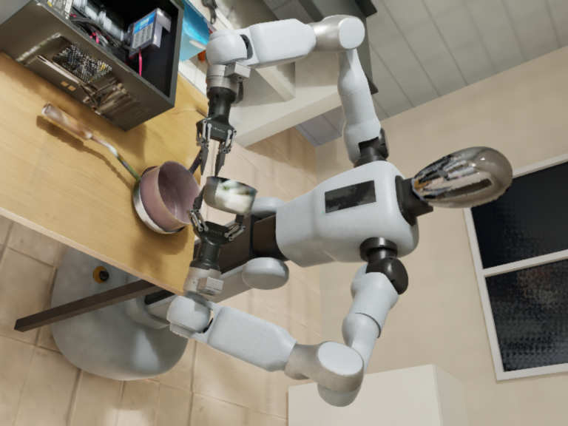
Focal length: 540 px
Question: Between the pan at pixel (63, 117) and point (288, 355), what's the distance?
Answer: 0.76 meters.

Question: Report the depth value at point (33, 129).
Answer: 1.25 meters.

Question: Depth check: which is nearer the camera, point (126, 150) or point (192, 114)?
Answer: Point (126, 150).

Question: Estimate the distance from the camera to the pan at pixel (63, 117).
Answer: 1.27 meters.

